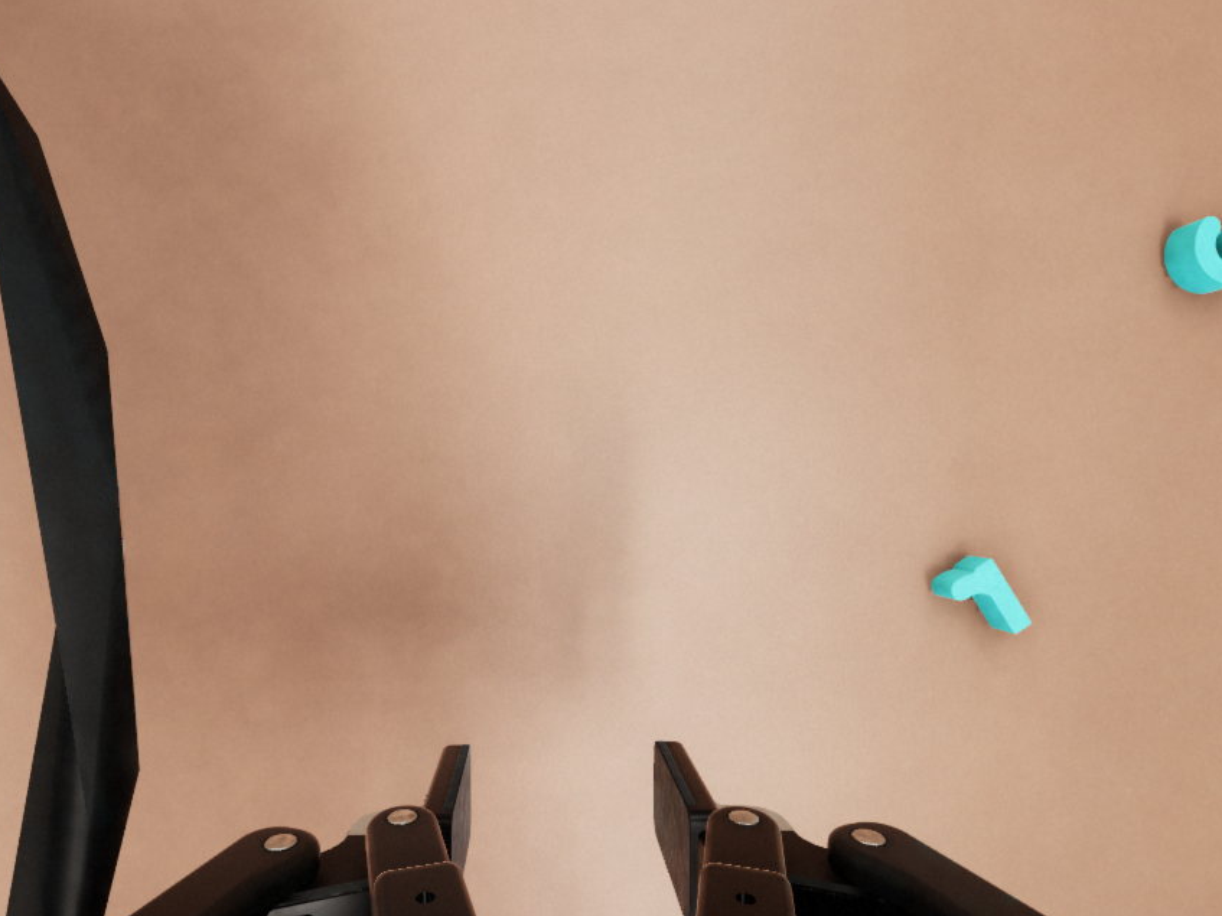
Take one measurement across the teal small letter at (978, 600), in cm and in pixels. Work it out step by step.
Real size ≈ 2.5 cm
Endpoints: (955, 564), (997, 628)
Size in pixels = √((997 − 955)² + (628 − 564)²) = 77 px
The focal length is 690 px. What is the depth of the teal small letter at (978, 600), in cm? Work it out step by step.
Distance from the camera = focal length × real size / size in pixels = 690 × 2.5 / 77 = 22.4 cm
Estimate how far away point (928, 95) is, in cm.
22.7
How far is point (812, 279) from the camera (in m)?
0.226
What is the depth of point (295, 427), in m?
0.220
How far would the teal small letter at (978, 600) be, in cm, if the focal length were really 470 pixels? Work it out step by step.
Distance from the camera = focal length × real size / size in pixels = 470 × 2.5 / 77 = 15.3 cm
